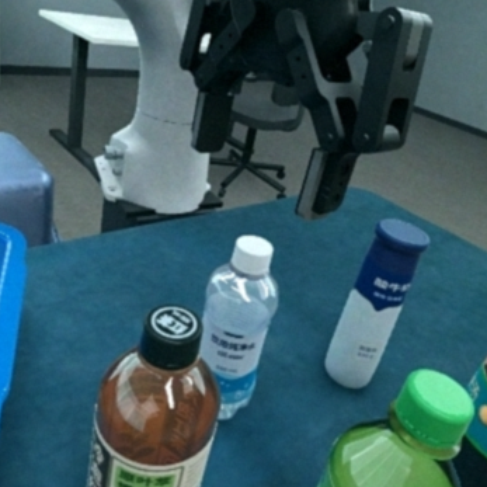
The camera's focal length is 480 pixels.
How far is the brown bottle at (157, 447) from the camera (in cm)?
24.6
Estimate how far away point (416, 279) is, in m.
0.71
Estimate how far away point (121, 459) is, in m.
0.24
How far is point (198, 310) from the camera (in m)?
0.55
